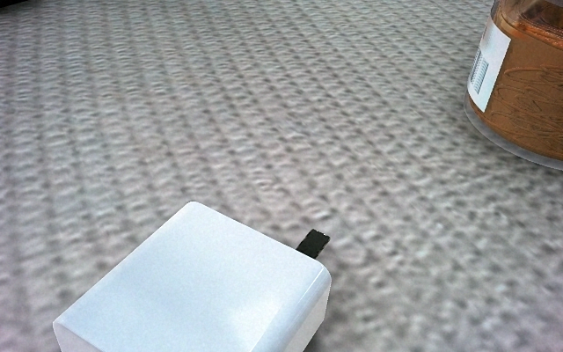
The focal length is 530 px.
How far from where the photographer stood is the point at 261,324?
4.76 inches

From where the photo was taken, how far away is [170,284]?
128mm

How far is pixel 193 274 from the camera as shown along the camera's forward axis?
0.429 ft

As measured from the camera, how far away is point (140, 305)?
4.83 inches

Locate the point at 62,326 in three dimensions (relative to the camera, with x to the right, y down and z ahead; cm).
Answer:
(-4.9, 3.4, 11.8)

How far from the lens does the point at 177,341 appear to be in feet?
0.381

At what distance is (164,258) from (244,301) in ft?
0.080

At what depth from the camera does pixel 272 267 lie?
0.134 meters

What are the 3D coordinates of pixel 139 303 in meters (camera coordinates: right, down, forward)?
(-0.033, 0.030, 0.123)

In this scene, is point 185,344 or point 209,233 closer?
point 185,344

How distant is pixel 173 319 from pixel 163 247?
0.89 inches

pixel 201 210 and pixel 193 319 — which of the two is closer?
pixel 193 319

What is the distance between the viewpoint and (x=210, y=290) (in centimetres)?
12.7

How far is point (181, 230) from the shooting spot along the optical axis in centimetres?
14.2

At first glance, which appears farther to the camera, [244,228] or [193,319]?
[244,228]

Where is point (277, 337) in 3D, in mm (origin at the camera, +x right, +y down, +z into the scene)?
(-1, 37, 120)

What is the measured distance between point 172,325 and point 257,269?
0.083 ft

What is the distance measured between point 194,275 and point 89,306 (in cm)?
2.5

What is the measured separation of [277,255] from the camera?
137 millimetres
